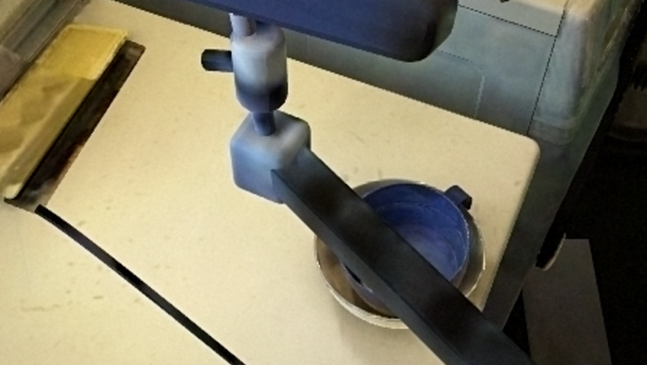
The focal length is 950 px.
[request] depth from camera for point (336, 287)
Round it.
[reply] 31 inches
[request] Of point (51, 131) and point (125, 275), which lies nearer to the camera?
[reply] Point (125, 275)
[request] Depth reading at point (170, 151)? Round it.
[reply] 35 inches
[request] At what distance from the camera does point (28, 129) appear? Round it.
[reply] 35 inches
